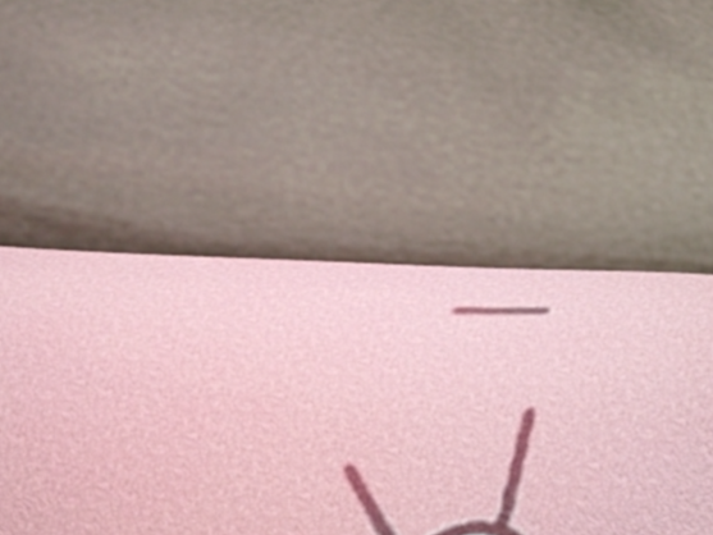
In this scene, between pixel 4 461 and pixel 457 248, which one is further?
pixel 457 248

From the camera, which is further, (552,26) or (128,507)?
(552,26)

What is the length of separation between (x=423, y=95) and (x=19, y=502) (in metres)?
0.155

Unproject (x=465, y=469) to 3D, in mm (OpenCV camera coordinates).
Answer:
(26, 48, 857)

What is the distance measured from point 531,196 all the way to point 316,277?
69 mm

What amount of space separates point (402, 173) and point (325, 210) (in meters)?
0.022

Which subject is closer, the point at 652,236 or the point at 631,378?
the point at 631,378

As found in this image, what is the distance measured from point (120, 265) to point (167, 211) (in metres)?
0.033

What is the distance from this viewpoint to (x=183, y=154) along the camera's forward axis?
36.21 inches

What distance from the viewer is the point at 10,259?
2.926 ft

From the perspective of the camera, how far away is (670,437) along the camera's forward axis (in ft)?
2.818

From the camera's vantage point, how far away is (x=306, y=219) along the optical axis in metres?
0.922

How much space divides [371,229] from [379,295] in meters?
0.042

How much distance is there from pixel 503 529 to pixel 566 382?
1.54 inches

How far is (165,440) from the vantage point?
33.90 inches

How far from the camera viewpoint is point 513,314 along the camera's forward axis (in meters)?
0.878

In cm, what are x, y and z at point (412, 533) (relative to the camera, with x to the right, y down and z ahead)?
(1.3, 6.3, 85.4)

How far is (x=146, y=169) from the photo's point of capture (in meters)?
0.919

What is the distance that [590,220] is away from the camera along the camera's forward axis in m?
0.930

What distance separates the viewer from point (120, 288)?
88.3 centimetres

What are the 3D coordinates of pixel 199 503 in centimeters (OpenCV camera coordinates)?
(-3.7, 5.6, 85.7)
